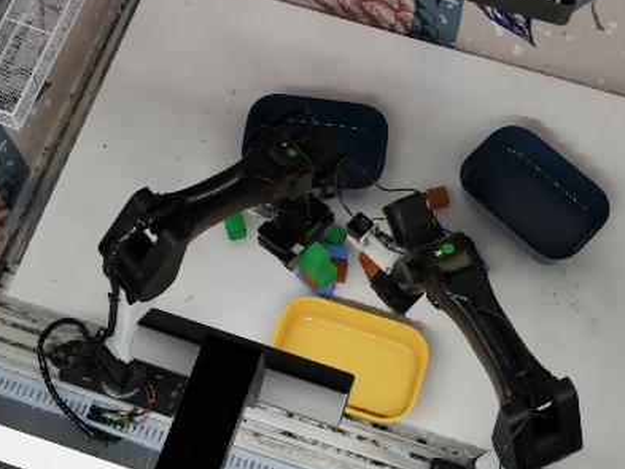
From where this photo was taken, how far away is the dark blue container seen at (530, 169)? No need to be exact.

182cm.

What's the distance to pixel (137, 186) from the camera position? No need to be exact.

180cm.

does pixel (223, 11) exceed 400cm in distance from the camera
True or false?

False.

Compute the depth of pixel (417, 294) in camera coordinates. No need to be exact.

147cm.

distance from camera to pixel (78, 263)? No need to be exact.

175cm.

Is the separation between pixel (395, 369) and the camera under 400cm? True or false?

True.

